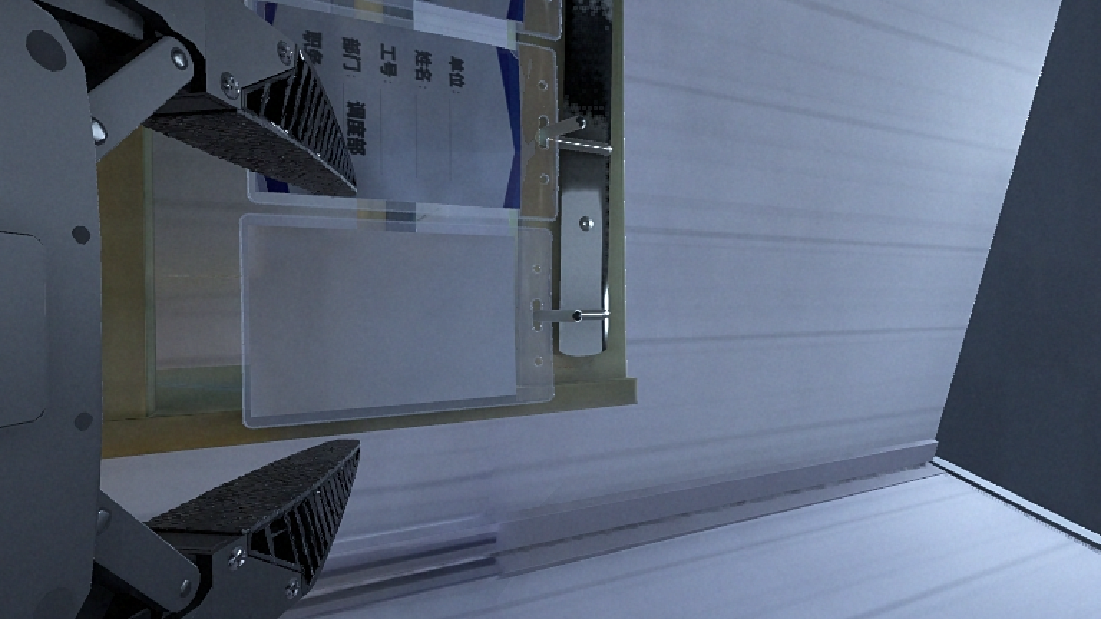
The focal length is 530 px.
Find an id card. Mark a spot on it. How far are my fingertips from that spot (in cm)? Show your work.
Where the fingertips would meet: at (365, 317), depth ≈ 19.9 cm
Id card: at (469, 294), depth ≈ 21.7 cm
Forward = object depth − fingertip depth = 21.7 − 19.9 = 1.8 cm
Right of the fingertips ≈ 3.6 cm
Down from the fingertips ≈ -0.9 cm
Total distance = √(forward² + right² + down²) = √(1.8² + 3.6² + (-0.9)²) = 4.1 cm
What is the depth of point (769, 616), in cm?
56.8
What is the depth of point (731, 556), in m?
0.656
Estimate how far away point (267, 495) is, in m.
0.136
